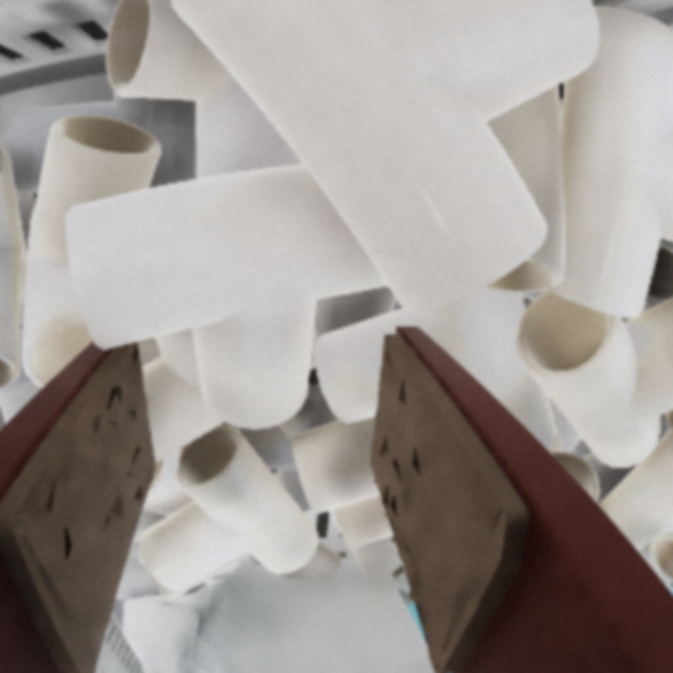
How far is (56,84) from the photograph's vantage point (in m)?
0.08

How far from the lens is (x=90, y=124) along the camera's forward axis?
6.4 centimetres

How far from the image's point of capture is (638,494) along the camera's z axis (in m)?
0.09

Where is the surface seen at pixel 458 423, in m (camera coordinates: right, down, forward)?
(0.011, 0.008, 0.041)

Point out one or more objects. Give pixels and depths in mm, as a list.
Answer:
- white fitting (237,239): 48 mm

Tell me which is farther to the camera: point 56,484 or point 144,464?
point 144,464

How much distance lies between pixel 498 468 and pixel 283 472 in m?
0.09

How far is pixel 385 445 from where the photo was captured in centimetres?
6.2

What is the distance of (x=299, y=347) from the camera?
0.06 metres

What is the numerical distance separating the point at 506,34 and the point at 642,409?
0.06 meters

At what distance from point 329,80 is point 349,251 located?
22 millimetres

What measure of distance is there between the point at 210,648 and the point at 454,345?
0.352 feet

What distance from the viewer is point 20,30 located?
5.0 centimetres

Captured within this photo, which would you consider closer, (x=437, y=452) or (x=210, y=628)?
(x=437, y=452)

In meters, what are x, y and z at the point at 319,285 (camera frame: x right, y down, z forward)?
(-0.002, -0.006, 0.055)

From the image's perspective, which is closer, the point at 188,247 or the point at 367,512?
the point at 188,247

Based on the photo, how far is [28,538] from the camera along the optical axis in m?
0.03

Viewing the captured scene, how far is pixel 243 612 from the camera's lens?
121 millimetres
